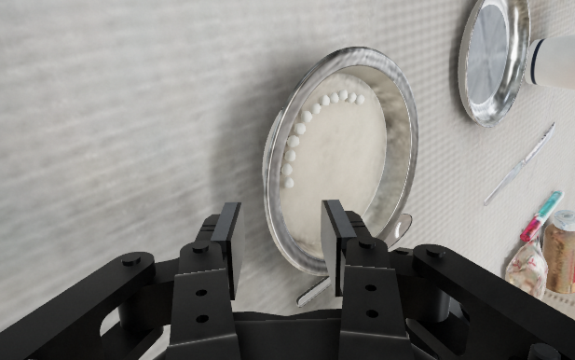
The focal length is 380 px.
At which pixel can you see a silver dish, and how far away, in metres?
(499, 48), 0.399 metres

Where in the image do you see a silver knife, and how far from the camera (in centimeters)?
(514, 172), 50.9 centimeters

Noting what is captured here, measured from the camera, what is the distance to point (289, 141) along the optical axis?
0.685 ft

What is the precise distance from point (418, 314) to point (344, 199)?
0.484ft

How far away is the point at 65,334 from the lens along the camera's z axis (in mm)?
81

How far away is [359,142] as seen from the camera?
25.2cm

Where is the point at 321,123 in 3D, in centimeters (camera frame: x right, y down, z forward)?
(2.0, -3.3, 22.6)

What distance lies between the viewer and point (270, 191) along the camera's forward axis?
189mm

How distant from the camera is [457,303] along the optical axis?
201 mm

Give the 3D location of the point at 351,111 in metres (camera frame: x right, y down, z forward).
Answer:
(0.040, -0.043, 0.241)

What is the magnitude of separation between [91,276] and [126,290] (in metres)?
0.011

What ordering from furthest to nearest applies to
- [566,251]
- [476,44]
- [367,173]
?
[566,251], [476,44], [367,173]

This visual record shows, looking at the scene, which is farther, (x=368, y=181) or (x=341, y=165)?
(x=368, y=181)

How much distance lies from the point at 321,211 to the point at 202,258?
0.203ft

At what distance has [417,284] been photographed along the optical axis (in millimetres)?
107

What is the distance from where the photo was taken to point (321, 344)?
7.7cm

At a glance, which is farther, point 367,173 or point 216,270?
point 367,173

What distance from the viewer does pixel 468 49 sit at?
1.083 ft
